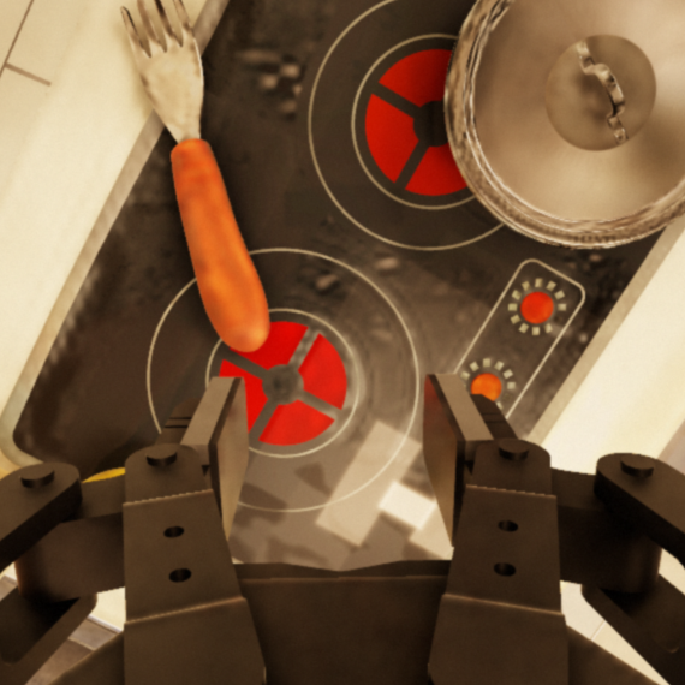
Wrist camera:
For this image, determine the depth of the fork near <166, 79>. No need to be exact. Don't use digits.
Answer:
Twenty-five centimetres.
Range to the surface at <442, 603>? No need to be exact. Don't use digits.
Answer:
Seven centimetres.
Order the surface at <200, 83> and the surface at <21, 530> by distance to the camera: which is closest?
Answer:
The surface at <21, 530>.
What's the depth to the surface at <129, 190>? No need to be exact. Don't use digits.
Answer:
Twenty-six centimetres.
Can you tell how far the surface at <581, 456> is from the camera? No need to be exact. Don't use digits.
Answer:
Twenty-nine centimetres.
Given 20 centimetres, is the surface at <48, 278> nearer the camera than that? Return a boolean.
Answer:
False
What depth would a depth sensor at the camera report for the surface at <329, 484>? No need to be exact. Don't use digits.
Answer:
Twenty-eight centimetres.
